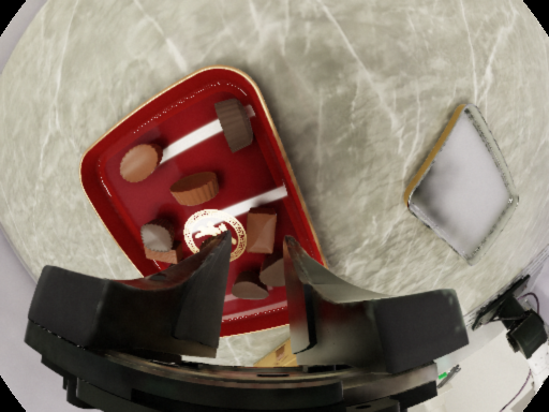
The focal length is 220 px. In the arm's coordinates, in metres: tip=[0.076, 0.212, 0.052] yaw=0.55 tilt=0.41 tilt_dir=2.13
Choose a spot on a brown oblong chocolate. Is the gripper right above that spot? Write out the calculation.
Brown oblong chocolate: pixel (142, 160)
Going straight down, the gripper lands at: (258, 203)
Gap right in the image ≈ -0.084 m
Gap up in the image ≈ 0.040 m
Image right, in the arm's axes = (cos(yaw), sin(yaw)) = (cos(0.55), sin(0.55)) = (0.853, 0.523)
Image up, in the arm's axes = (-sin(yaw), cos(yaw)) = (-0.523, 0.853)
Move = gap right × image right + gap up × image up = -0.084 × (0.853, 0.523) + 0.040 × (-0.523, 0.853) = (-0.093, -0.010) m
New position = tip + move = (0.076, 0.212) + (-0.093, -0.010) = (-0.017, 0.202) m
Distance to move = √((-0.093)² + (-0.010)²) = 0.094 m
Lined up (within 0.02 m)? 0.094 ≥ 0.02, so no
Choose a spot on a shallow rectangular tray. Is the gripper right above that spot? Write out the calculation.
Shallow rectangular tray: pixel (473, 204)
Going straight down, the gripper lands at: (258, 203)
Gap right in the image ≈ 0.239 m
Gap up in the image ≈ 0.002 m
Image right, in the arm's axes = (cos(yaw), sin(yaw)) = (cos(0.55), sin(0.55)) = (0.853, 0.523)
Image up, in the arm's axes = (-sin(yaw), cos(yaw)) = (-0.523, 0.853)
Move = gap right × image right + gap up × image up = 0.239 × (0.853, 0.523) + 0.002 × (-0.523, 0.853) = (0.203, 0.127) m
New position = tip + move = (0.076, 0.212) + (0.203, 0.127) = (0.279, 0.339) m
Distance to move = √(0.203² + 0.127²) = 0.239 m
Lined up (within 0.02 m)? 0.239 ≥ 0.02, so no
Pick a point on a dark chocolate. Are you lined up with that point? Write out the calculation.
Dark chocolate: pixel (241, 130)
Going straight down, the gripper lands at: (258, 203)
Gap right in the image ≈ -0.009 m
Gap up in the image ≈ 0.057 m
Image right, in the arm's axes = (cos(yaw), sin(yaw)) = (cos(0.55), sin(0.55)) = (0.853, 0.523)
Image up, in the arm's axes = (-sin(yaw), cos(yaw)) = (-0.523, 0.853)
Move = gap right × image right + gap up × image up = -0.009 × (0.853, 0.523) + 0.057 × (-0.523, 0.853) = (-0.037, 0.044) m
New position = tip + move = (0.076, 0.212) + (-0.037, 0.044) = (0.039, 0.256) m
Distance to move = √((-0.037)² + 0.044²) = 0.057 m
Lined up (within 0.02 m)? 0.057 ≥ 0.02, so no
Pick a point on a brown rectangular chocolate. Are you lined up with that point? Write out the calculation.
Brown rectangular chocolate: pixel (263, 238)
Going straight down, the gripper lands at: (258, 203)
Gap right in the image ≈ 0.004 m
Gap up in the image ≈ -0.026 m
Image right, in the arm's axes = (cos(yaw), sin(yaw)) = (cos(0.55), sin(0.55)) = (0.853, 0.523)
Image up, in the arm's axes = (-sin(yaw), cos(yaw)) = (-0.523, 0.853)
Move = gap right × image right + gap up × image up = 0.004 × (0.853, 0.523) + (-0.026) × (-0.523, 0.853) = (0.017, -0.020) m
New position = tip + move = (0.076, 0.212) + (0.017, -0.020) = (0.093, 0.192) m
Distance to move = √(0.017² + (-0.020)²) = 0.026 m
Lined up (within 0.02 m)? 0.026 ≥ 0.02, so no
